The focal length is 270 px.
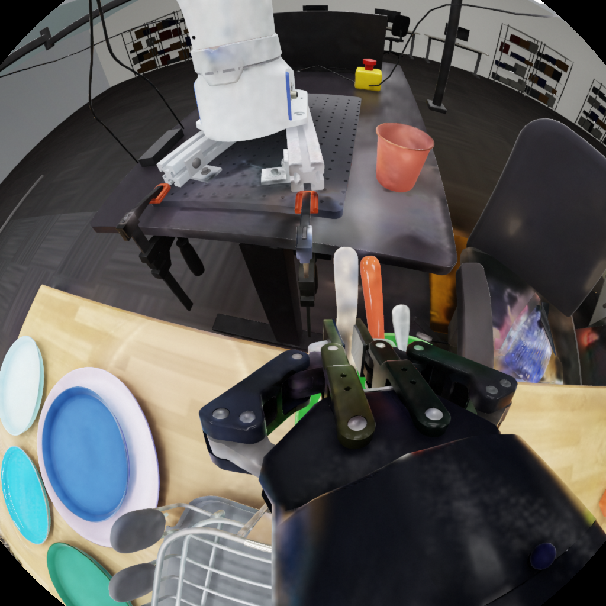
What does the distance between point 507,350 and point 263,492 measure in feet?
1.778

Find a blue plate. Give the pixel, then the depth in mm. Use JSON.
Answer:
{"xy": [80, 484], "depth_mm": 206}

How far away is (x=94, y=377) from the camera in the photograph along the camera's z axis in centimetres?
26.9

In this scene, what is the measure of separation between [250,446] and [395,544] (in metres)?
0.062

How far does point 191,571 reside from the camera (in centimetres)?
15.8

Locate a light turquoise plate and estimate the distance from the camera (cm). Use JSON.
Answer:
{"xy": [26, 370], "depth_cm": 28.0}

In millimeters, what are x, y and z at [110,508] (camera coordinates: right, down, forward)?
(-240, 257, 197)

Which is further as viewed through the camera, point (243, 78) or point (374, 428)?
point (243, 78)

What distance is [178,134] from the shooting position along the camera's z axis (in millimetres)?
455

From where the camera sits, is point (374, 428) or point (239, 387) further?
point (239, 387)

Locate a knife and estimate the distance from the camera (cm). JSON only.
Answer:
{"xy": [371, 293], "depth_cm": 21.3}

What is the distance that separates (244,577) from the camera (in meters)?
0.157

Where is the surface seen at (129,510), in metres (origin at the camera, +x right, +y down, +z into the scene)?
(-0.208, 0.249, 0.200)

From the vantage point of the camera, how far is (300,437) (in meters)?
0.074

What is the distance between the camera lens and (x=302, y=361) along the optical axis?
0.115 m

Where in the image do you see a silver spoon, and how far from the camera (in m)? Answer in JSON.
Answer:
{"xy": [402, 331], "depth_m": 0.221}

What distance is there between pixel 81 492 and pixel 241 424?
1.229 feet

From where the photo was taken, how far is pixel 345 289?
15.0 centimetres

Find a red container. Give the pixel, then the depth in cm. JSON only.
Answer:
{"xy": [411, 151], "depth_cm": 27.0}

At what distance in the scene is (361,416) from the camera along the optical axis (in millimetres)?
74

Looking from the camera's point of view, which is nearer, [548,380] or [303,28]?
[548,380]

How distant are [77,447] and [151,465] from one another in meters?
0.141
